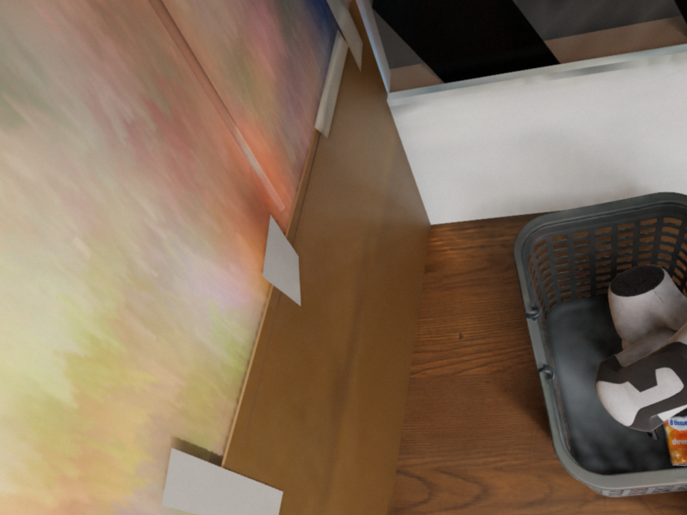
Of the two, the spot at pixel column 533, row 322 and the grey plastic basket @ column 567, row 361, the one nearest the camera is the spot at pixel column 533, row 322.
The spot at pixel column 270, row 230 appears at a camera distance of 29.0 in.
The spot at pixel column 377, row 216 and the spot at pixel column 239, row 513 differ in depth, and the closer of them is the spot at pixel column 239, row 513.
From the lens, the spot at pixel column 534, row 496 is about 43.9 in away.
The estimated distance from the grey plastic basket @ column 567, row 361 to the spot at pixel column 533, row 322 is 9.9 in.
